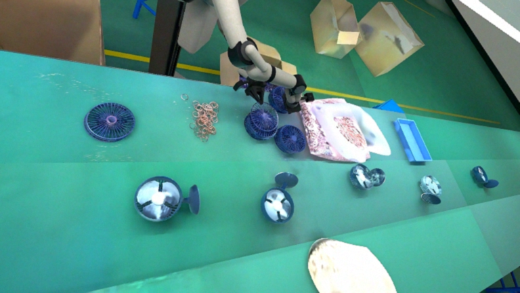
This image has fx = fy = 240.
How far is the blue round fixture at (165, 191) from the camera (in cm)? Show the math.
Real span ≈ 13.8 cm
Endpoints: (163, 176), (170, 217)
Apparent span = √((170 − 163)² + (217 − 176)²) = 42 px
Depth = focal length × real span / apparent span = 240 × 13.8 / 42 = 78.9 cm
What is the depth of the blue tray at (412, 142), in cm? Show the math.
Real span ≈ 33.5 cm
Endpoints: (401, 118), (421, 161)
Apparent span = √((421 − 401)² + (161 − 118)²) = 47 px
Depth = focal length × real span / apparent span = 240 × 33.5 / 47 = 171.1 cm
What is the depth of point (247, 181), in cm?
100.4
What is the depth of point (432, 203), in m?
1.513
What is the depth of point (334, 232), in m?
1.108
